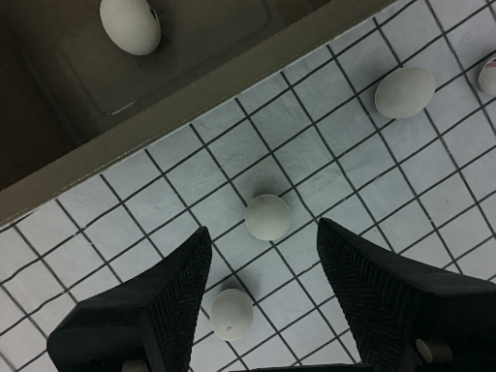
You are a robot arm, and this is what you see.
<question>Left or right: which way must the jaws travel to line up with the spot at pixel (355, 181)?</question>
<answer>right</answer>
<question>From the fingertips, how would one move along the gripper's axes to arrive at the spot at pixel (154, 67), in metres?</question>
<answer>0.090m left, 0.108m up, 0.096m forward</answer>
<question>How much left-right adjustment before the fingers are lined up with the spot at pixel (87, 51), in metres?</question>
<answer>0.147m left</answer>
